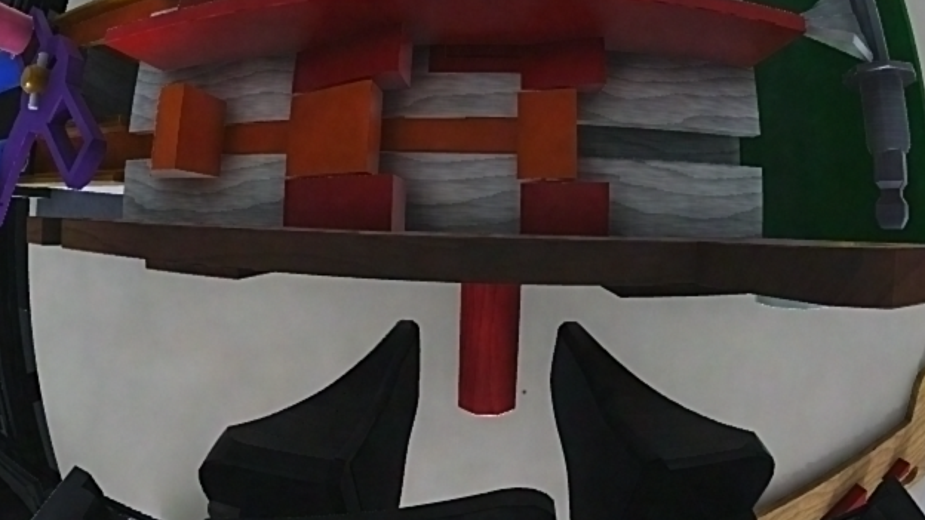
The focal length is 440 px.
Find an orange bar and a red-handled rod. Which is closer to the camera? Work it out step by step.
Orange bar: at (197, 128), depth ≈ 8.9 cm
Red-handled rod: at (495, 393), depth ≈ 11.1 cm
Depths: 8.9 < 11.1
Answer: orange bar
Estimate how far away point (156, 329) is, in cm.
19.0
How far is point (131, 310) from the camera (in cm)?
19.1
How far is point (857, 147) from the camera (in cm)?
11.3
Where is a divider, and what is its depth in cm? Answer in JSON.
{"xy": [559, 27], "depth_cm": 8.7}
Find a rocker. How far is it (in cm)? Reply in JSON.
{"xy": [60, 108], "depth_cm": 9.6}
